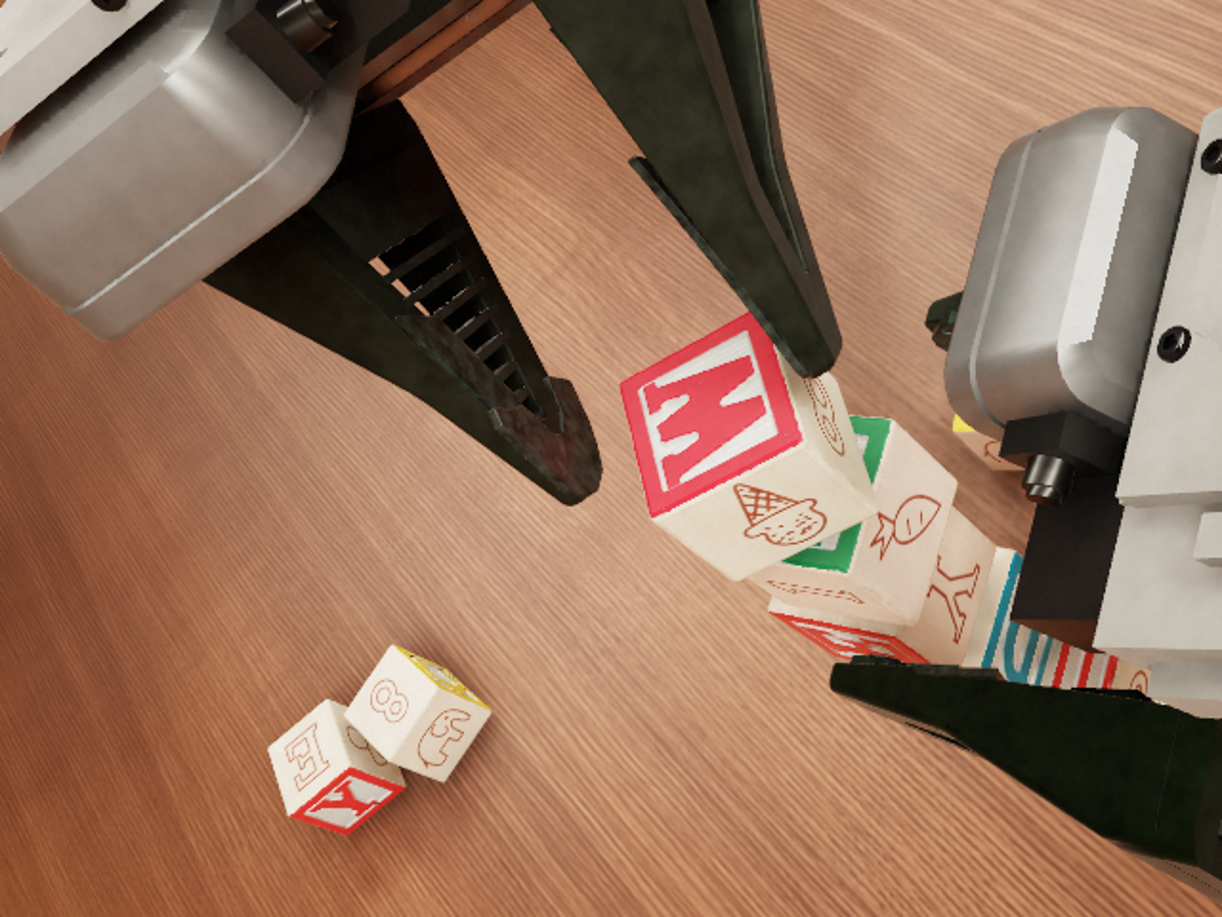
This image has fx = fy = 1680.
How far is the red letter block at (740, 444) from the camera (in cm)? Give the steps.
True size ≈ 4.1 cm
Endpoints: (691, 342), (793, 553)
Size in pixels = √((793 - 691)² + (553 - 342)²) = 234 px
Distance from the camera = focal length · true size / size in pixels = 1680 · 4.1 / 234 = 29.4 cm
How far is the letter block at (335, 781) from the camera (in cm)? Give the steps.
True size ≈ 4.2 cm
Endpoints: (290, 728), (367, 819)
Size in pixels = √((367 - 290)² + (819 - 728)²) = 119 px
Distance from the camera = focal length · true size / size in pixels = 1680 · 4.2 / 119 = 59.3 cm
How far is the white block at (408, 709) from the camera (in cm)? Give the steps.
True size ≈ 4.1 cm
Endpoints: (366, 680), (465, 748)
Size in pixels = √((465 - 366)² + (748 - 680)²) = 120 px
Distance from the camera = focal length · true size / size in pixels = 1680 · 4.1 / 120 = 57.4 cm
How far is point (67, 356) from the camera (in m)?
0.818
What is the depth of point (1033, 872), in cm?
44.8
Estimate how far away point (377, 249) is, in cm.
27.0
